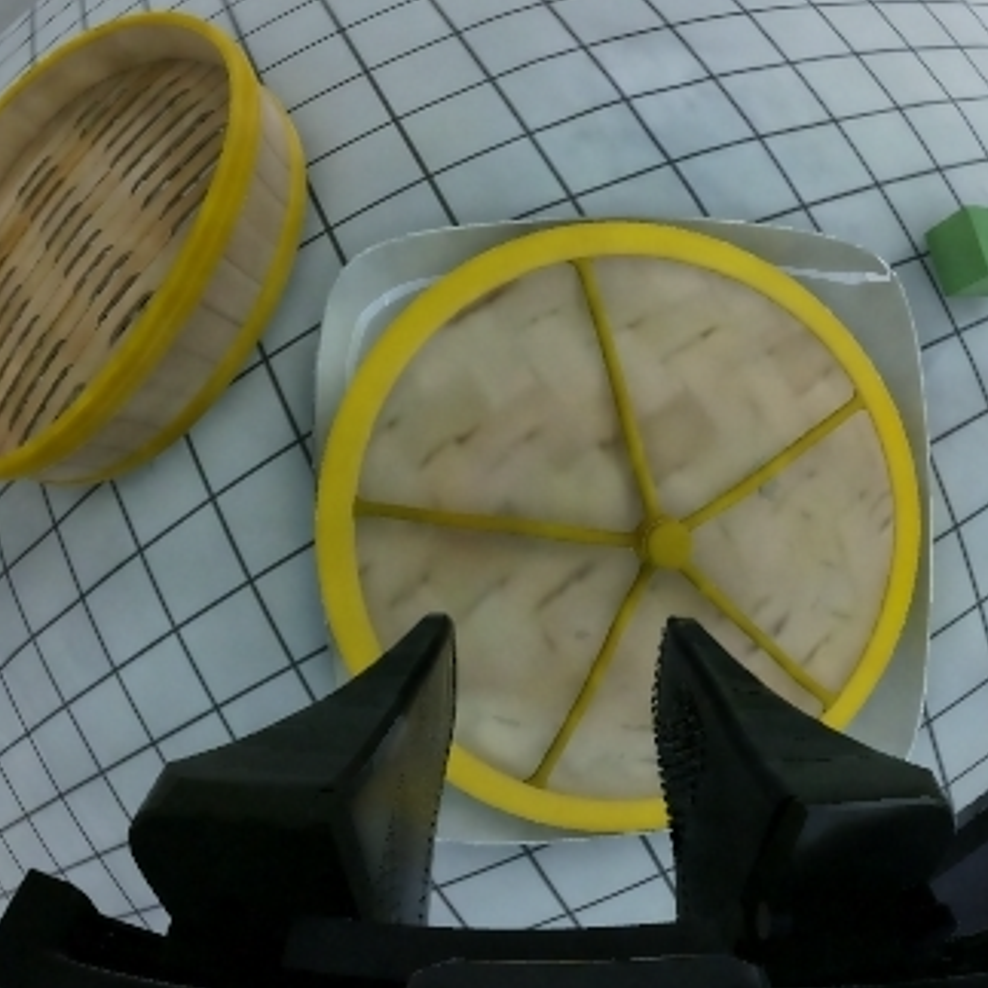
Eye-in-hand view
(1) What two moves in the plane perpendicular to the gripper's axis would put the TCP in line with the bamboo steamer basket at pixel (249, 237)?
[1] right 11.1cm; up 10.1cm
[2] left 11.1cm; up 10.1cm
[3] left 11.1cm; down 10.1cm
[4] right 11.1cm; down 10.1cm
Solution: [2] left 11.1cm; up 10.1cm
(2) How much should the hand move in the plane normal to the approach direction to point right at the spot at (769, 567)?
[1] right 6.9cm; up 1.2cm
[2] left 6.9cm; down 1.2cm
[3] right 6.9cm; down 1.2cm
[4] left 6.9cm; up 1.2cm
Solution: [3] right 6.9cm; down 1.2cm
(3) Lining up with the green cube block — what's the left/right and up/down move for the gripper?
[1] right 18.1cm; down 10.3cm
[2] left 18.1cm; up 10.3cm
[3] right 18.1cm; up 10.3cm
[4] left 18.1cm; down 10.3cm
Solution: [3] right 18.1cm; up 10.3cm
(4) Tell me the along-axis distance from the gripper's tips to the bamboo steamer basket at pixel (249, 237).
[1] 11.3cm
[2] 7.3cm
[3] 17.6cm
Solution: [1] 11.3cm
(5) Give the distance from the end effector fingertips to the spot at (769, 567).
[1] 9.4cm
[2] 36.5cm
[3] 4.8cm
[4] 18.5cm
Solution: [1] 9.4cm
